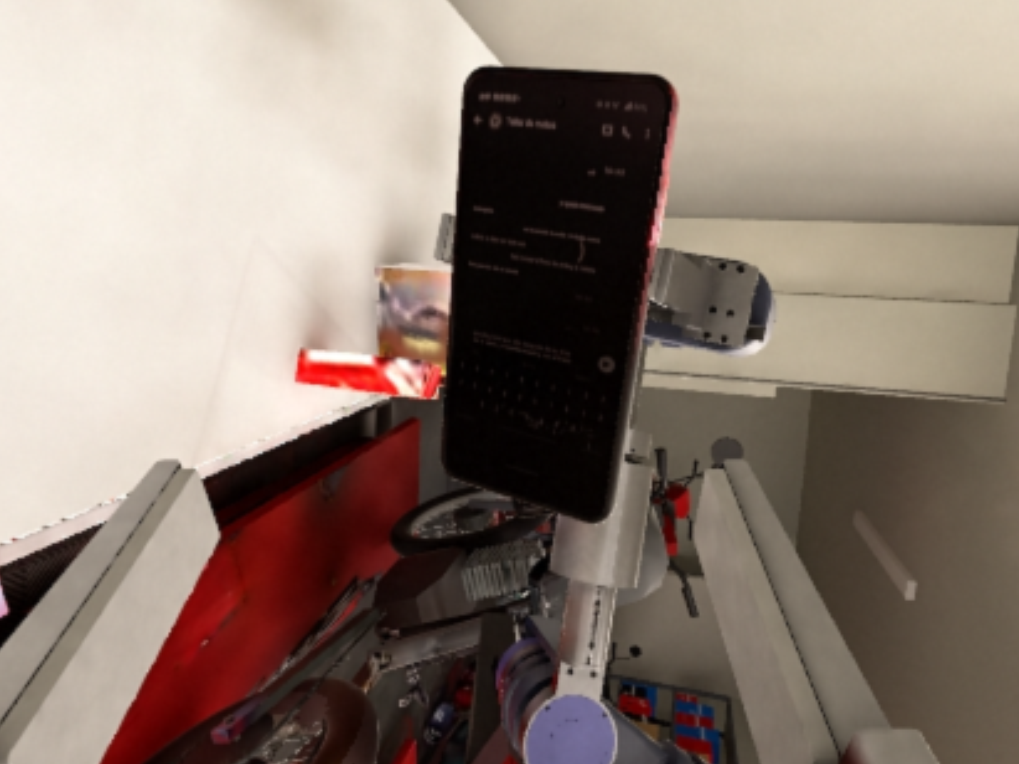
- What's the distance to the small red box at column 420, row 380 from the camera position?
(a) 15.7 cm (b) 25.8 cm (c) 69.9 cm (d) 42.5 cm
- d
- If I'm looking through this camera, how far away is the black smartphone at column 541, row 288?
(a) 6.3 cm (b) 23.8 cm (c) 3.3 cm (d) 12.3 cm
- b
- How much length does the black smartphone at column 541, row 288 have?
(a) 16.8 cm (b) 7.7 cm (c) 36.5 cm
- a
